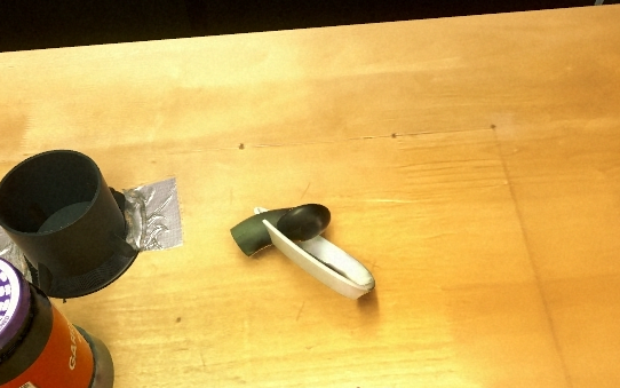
Relative to the camera, the black taped holder @ (77, 239) sits at a depth of 48.5 cm.
Point (368, 47) lies at a distance from the black taped holder @ (77, 239) of about 33.3 cm.
A straight line from point (161, 351) to point (427, 142) would be 28.0 cm long.
Ranking point (161, 351) and point (427, 142) by depth, the farther comes out as point (427, 142).
The vector from point (285, 157) to point (381, 110) has a length of 10.0 cm.
